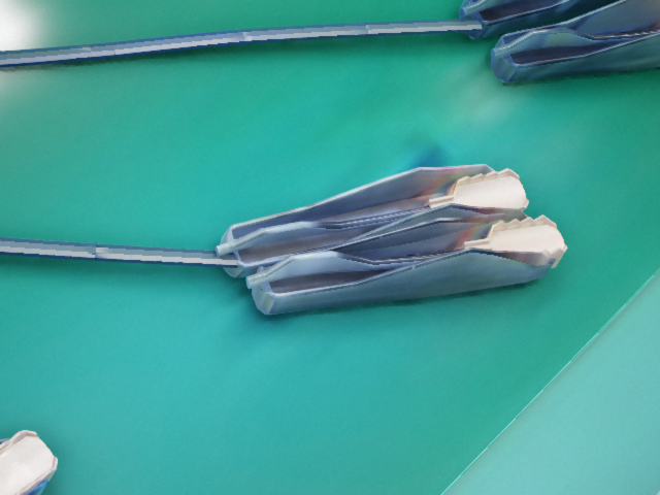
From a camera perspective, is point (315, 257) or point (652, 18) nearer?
point (315, 257)

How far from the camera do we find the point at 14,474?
568 mm

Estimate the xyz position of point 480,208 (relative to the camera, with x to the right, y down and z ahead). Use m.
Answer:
(0.057, -0.015, 0.669)

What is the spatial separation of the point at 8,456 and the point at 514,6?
315 mm

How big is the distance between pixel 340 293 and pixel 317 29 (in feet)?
0.410

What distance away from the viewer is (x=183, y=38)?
0.689 metres

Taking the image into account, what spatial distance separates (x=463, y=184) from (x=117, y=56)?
144 mm

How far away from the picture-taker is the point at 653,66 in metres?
0.766

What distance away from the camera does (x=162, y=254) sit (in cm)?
63.1

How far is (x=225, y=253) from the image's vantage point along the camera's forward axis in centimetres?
63.5

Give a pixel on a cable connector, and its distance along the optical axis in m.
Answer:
(312, 269), 0.638 m

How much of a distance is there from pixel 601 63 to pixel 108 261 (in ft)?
0.804

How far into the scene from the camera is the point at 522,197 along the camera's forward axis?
2.269 ft

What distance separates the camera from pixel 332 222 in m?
0.653

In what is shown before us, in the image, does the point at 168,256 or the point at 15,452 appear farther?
the point at 168,256

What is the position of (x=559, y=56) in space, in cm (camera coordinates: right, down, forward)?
(9.9, -8.2, 75.2)

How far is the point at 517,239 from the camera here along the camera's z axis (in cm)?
68.0

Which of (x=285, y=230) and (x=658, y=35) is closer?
(x=285, y=230)
